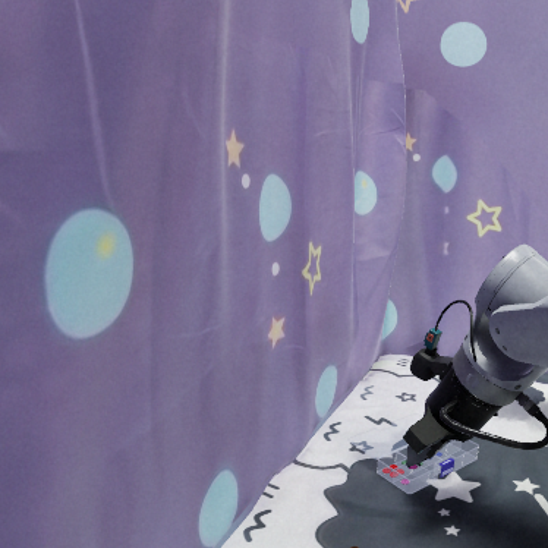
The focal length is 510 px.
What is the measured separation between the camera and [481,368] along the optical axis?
0.428 meters

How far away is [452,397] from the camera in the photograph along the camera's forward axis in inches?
18.43

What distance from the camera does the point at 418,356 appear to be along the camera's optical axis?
52.3 cm

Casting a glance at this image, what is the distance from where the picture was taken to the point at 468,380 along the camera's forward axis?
444 mm

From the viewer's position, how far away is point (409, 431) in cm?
47.0

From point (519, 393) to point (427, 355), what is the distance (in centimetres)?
11.2

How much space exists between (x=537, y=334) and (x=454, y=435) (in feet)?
0.554

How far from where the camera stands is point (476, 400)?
448 mm

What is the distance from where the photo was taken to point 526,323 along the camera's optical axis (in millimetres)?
365

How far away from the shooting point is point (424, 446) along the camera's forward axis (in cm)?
45.8

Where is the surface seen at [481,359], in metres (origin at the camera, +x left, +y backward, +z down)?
(-0.186, -0.432, 0.078)

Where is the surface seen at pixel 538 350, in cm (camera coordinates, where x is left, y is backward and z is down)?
(-20.9, -36.6, 6.2)

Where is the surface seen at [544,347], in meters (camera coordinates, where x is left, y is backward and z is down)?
(-0.210, -0.359, 0.058)

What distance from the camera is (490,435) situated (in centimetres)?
40.4
